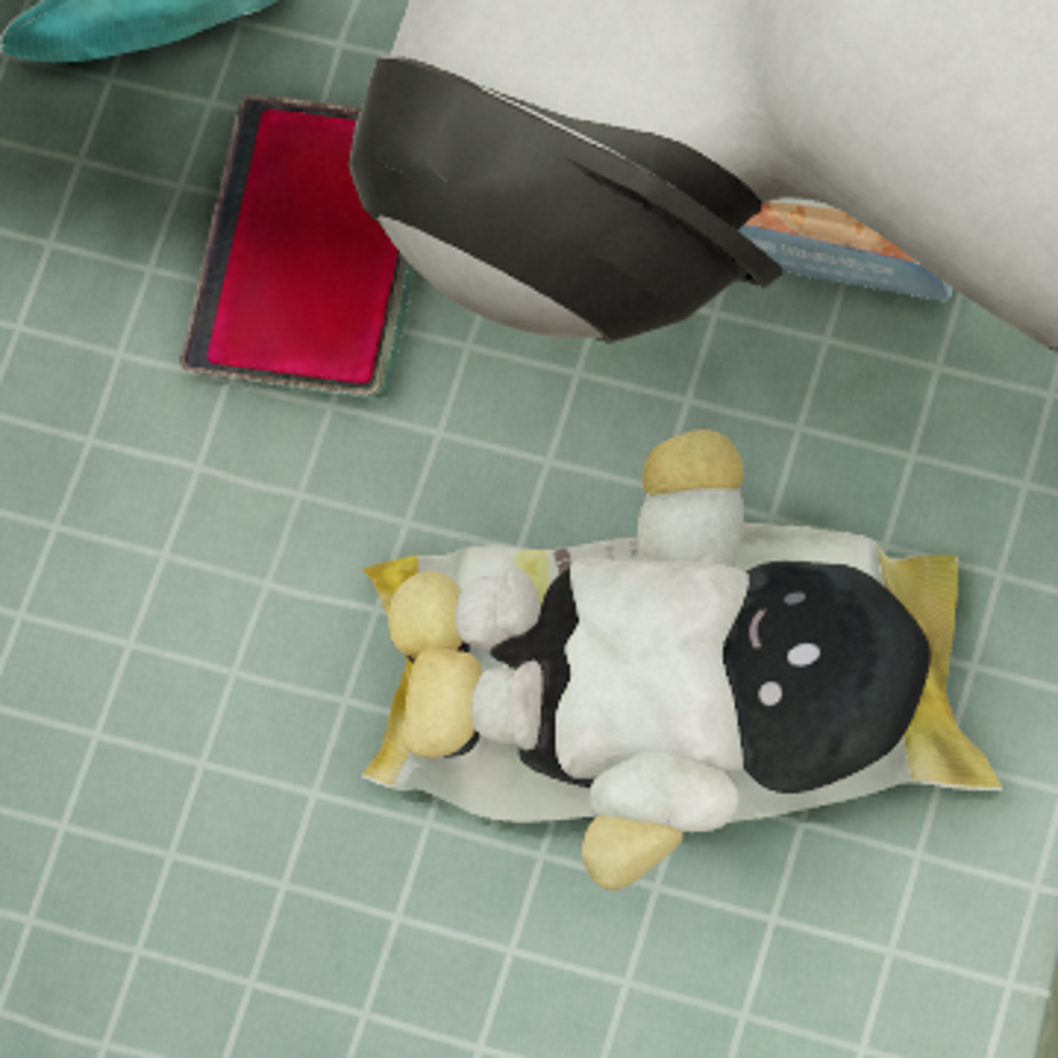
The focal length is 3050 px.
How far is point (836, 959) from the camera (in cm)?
115.4
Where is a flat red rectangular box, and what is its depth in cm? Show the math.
Pixel: (298, 274)
Opposite edges: (282, 384), (341, 105)
Span in the image = √((341 − 282)² + (384 − 105)²) = 285 px
True span ≈ 12.2 cm
Depth = focal length × true span ÷ span in the image = 3050 × 12.2 ÷ 285 = 130.6 cm
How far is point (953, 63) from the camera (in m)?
0.705
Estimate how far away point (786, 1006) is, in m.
1.150
